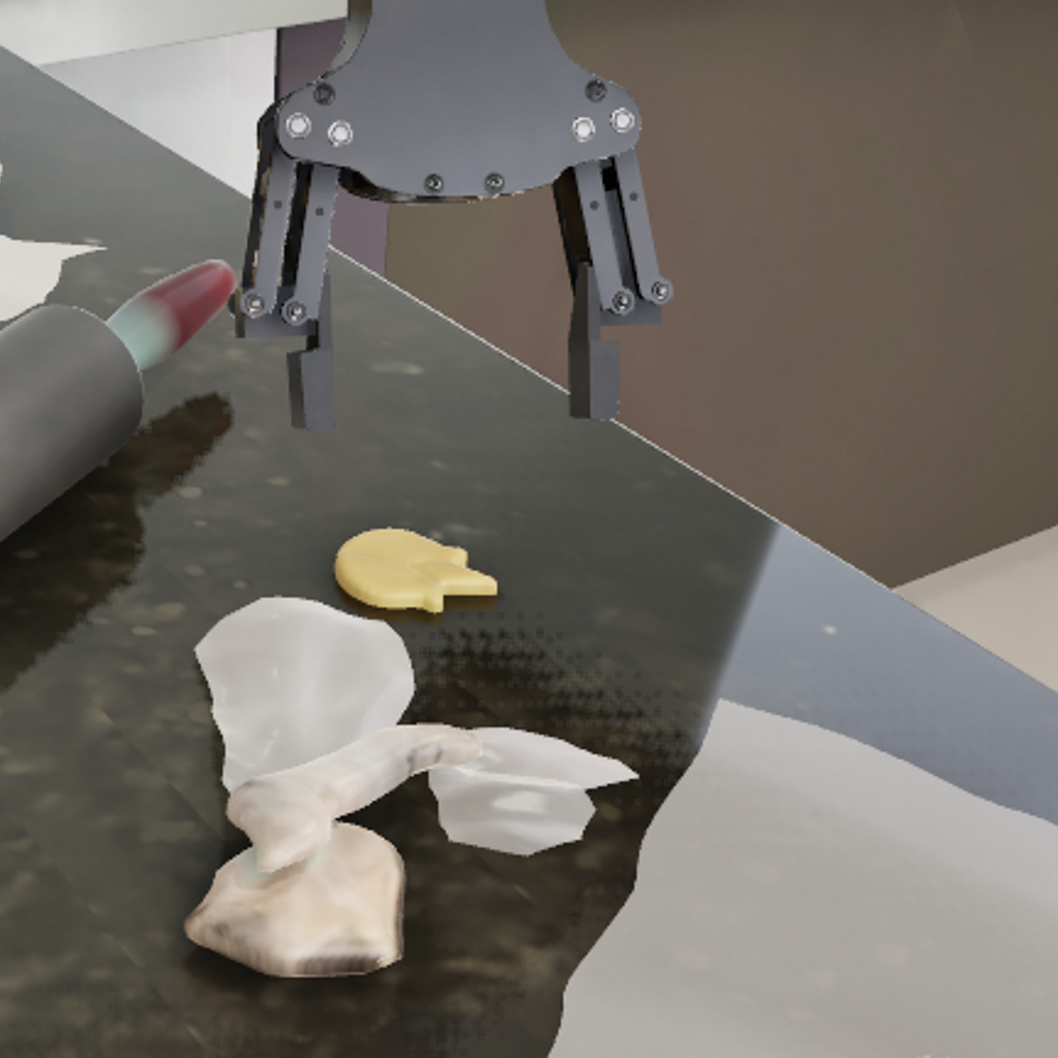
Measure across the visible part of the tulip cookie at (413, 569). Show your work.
Physical size ≈ 4.3 cm
Edge pixels: (335, 562), (489, 577)
Size in pixels = √((489 - 335)² + (577 - 562)²) = 155 px
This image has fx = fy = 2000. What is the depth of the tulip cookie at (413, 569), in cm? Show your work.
Depth = focal length · physical size / size in pixels = 2000 · 4.3 / 155 = 55.5 cm
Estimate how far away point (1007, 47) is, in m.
1.765
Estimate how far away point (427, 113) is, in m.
0.472
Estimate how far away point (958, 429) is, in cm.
199.5
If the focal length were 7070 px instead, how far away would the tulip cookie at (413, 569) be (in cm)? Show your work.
Depth = focal length · physical size / size in pixels = 7070 · 4.3 / 155 = 196.1 cm
